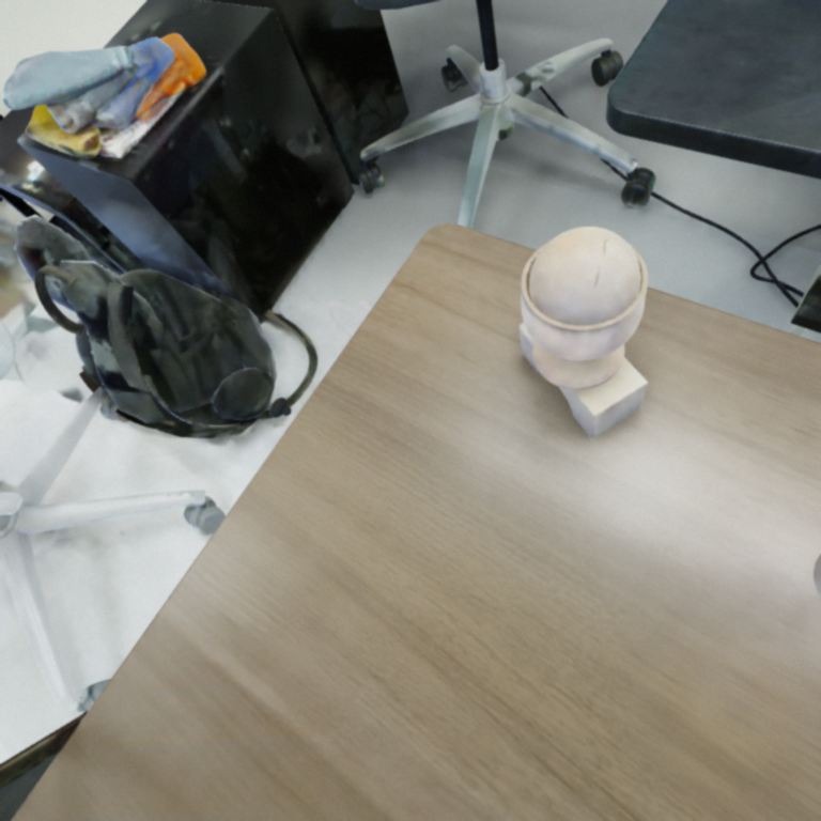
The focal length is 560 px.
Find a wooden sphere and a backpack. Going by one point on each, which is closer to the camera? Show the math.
Wooden sphere: pixel (604, 269), depth ≈ 19.6 cm
Backpack: pixel (168, 383), depth ≈ 111.3 cm
Comparison: 19.6 < 111.3
Closer: wooden sphere
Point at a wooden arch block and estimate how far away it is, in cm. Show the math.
Location: (601, 407)
Edges: (572, 414), (644, 378)
Size in the image = sqrt((644 - 572)^2 + (414 - 378)^2) = 80 px
Real size ≈ 3.8 cm
Distance from the camera = focal length * real size / size in the image = 560 * 3.8 / 80 = 26.6 cm
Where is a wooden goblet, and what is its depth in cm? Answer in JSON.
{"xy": [584, 370], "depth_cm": 25.2}
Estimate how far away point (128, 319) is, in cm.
86.3
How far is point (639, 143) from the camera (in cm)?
122.9
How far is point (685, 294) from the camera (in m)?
1.056
